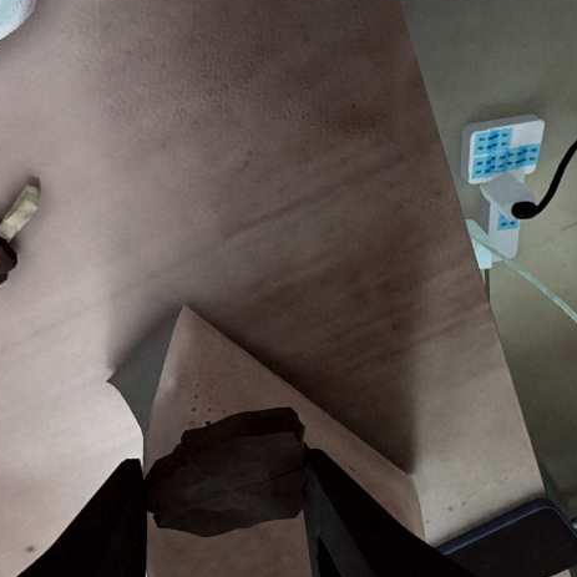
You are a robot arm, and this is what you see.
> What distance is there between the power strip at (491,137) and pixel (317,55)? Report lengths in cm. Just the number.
70.1
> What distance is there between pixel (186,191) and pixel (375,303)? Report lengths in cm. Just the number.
10.3
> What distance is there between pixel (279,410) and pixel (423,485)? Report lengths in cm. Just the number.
29.5
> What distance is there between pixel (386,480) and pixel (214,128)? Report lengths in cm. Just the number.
19.2
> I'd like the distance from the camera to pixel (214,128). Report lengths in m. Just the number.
0.243
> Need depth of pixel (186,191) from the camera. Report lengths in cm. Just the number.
25.4
